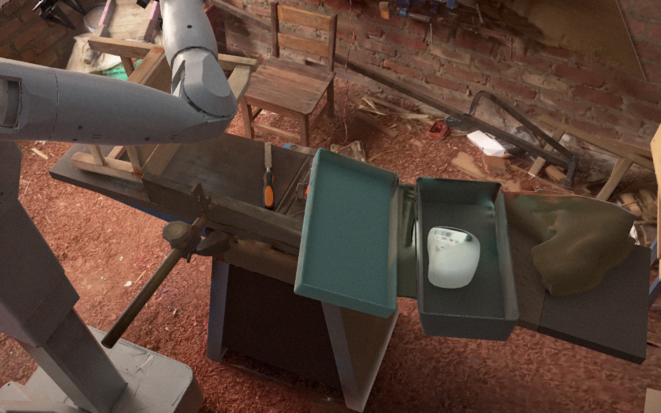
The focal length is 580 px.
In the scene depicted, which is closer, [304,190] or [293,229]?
[293,229]

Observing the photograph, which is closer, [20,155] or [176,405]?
[20,155]

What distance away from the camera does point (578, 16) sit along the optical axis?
2.381 metres

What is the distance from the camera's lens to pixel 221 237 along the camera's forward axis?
4.997 feet

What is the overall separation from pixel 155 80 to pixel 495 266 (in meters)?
1.001

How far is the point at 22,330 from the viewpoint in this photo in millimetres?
1317

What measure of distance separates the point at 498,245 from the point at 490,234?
0.163ft

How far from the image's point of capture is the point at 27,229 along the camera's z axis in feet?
3.999

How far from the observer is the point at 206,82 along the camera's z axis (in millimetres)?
1057

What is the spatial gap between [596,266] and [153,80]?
48.35 inches

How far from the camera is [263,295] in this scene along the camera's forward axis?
1744 mm

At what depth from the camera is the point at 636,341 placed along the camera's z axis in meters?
1.305

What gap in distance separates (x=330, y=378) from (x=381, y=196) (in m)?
0.767

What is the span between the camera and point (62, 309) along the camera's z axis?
1419 mm

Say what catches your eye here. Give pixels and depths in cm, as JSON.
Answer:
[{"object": "teal toolbox", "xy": [365, 259], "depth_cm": 134.6}, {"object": "brown wooden chair", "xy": [277, 87], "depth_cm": 274.0}]

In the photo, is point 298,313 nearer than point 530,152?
Yes

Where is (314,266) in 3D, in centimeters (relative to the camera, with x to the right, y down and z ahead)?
(-3.5, 13.2, 128.1)

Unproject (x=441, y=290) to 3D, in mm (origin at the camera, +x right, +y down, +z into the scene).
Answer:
(269, 202, 1394)
